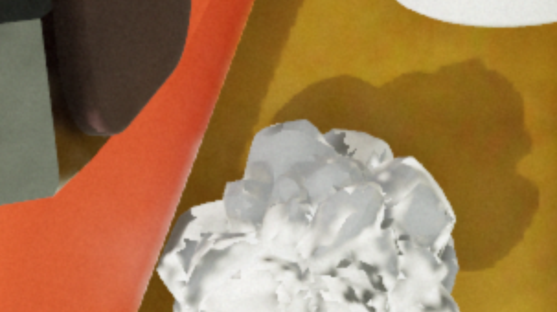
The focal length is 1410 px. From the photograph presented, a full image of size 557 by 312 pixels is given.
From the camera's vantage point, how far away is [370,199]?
22.0 centimetres

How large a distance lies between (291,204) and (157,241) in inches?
0.89

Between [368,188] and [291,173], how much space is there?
16 mm

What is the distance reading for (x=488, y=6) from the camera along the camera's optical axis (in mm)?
206

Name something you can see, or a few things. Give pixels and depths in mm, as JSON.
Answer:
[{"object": "crumpled paper", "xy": [317, 226], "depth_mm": 222}]

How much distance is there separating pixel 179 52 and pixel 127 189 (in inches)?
2.93

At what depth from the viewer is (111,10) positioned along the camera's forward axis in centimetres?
11.9

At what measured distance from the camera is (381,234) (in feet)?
0.733

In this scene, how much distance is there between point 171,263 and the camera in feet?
0.778

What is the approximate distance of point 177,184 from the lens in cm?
22.5

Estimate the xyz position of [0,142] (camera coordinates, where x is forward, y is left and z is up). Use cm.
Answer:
(11.4, 2.2, 0.1)

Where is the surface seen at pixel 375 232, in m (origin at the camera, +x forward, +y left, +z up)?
(0.223, -0.015, -0.012)

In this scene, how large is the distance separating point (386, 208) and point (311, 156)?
1.6cm

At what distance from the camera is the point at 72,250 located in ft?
0.677

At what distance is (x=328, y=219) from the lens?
22.1 cm
